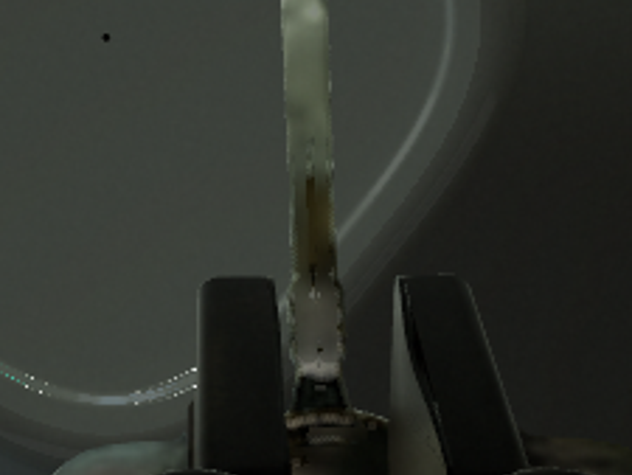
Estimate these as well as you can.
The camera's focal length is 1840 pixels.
The depth offset of pixel (346, 451) relative to pixel (439, 335) is 36 millimetres.
Measured from the camera, pixel (512, 465) is 142 millimetres away.
The straight-line distance between pixel (203, 366) and pixel (512, 465) is 29 millimetres.
